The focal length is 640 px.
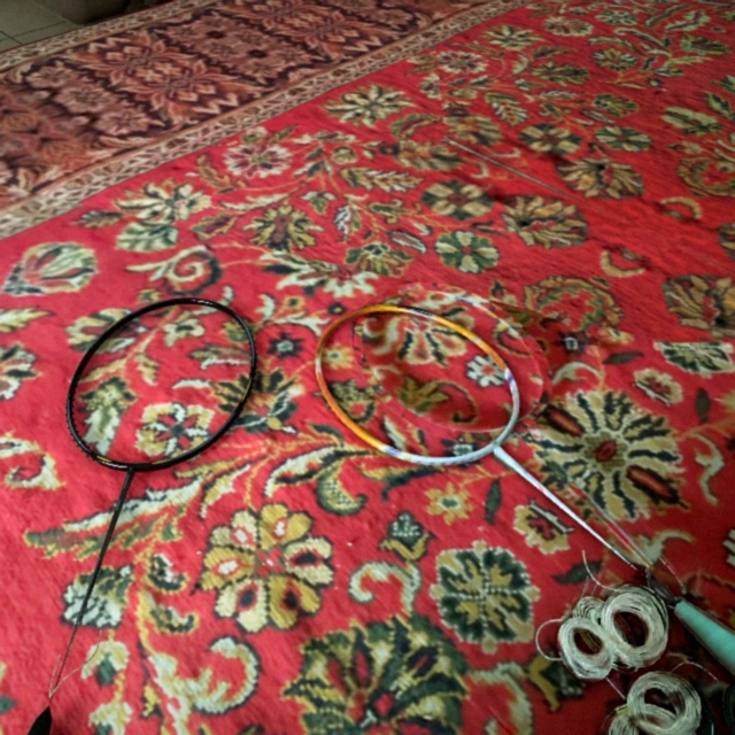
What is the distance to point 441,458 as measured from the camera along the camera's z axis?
2.048 feet

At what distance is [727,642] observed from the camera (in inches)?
19.35

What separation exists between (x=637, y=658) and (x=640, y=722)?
4.5 cm

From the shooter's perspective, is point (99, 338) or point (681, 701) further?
point (99, 338)

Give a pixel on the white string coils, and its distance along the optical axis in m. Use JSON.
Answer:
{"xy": [639, 717], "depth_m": 0.463}

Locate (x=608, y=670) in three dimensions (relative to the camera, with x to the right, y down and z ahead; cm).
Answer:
(18.5, 23.2, 48.8)

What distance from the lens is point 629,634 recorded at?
518mm

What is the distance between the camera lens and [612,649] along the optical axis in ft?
1.616

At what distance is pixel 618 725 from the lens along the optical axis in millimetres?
472

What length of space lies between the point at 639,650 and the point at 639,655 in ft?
0.070

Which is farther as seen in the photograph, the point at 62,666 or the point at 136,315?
the point at 136,315

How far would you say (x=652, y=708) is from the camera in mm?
482

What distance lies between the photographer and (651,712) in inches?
18.77

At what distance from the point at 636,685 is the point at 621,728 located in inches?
1.28

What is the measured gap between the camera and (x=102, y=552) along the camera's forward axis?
552 mm

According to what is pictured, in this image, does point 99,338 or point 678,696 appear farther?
point 99,338

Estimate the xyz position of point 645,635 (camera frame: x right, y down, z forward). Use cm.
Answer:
(22.2, 21.4, 50.7)

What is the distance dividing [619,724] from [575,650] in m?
0.056
